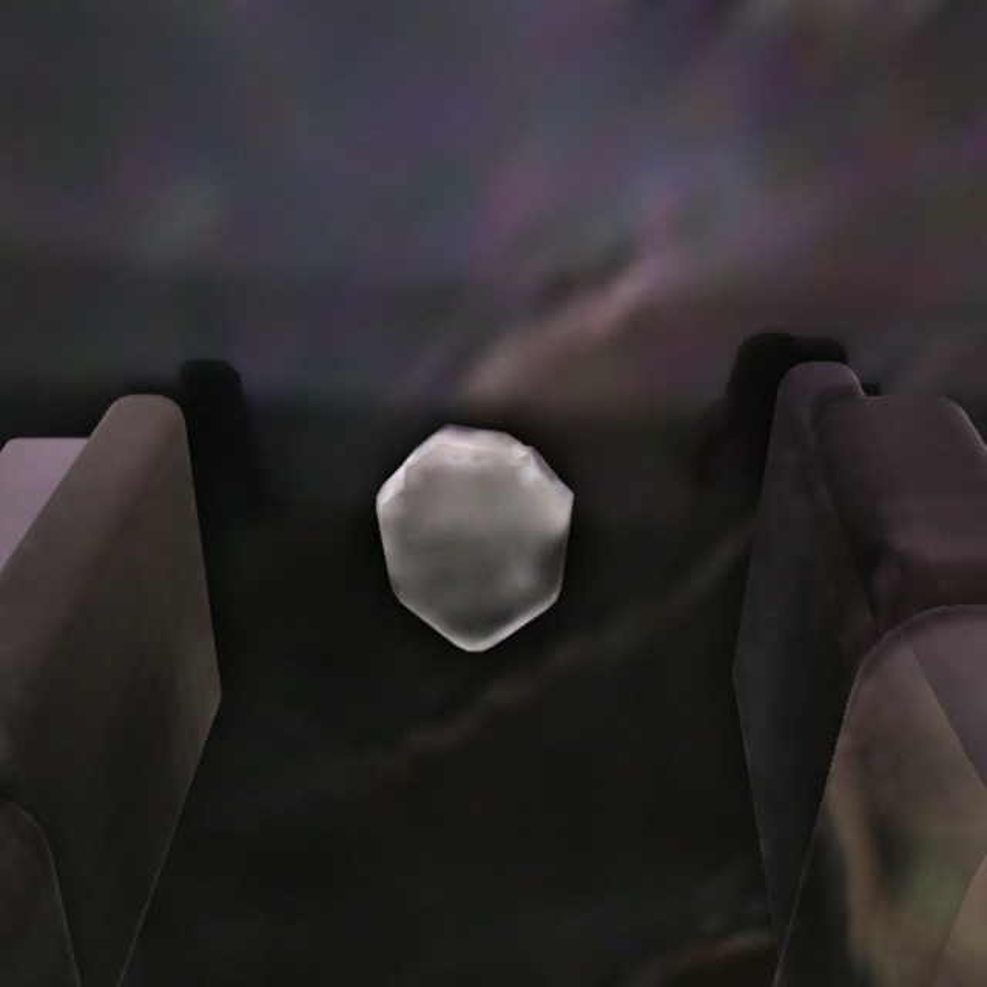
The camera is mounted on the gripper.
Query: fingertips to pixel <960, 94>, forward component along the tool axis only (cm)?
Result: 1.4 cm
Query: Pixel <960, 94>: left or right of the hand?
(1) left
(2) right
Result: 2
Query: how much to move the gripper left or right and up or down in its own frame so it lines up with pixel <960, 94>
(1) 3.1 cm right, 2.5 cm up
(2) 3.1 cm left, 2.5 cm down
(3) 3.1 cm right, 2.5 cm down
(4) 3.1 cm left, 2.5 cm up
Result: 1
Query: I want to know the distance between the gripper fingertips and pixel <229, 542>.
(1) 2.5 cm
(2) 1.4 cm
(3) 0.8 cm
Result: 1
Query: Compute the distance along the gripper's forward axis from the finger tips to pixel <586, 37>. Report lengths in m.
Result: 0.014 m
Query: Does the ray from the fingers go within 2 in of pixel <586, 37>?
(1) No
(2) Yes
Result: 2
